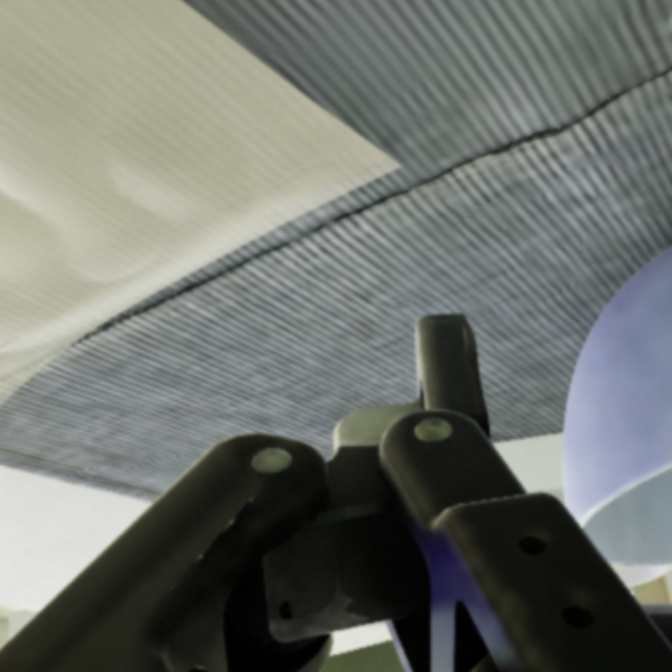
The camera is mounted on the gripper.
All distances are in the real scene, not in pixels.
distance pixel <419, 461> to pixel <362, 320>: 8 inches.
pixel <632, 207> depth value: 12 inches.
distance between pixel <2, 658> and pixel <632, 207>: 9 inches.
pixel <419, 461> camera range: 5 inches.
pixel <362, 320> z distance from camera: 13 inches.
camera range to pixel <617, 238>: 12 inches.
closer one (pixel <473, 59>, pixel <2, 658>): Pixel <2, 658>.
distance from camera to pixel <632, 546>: 14 inches.
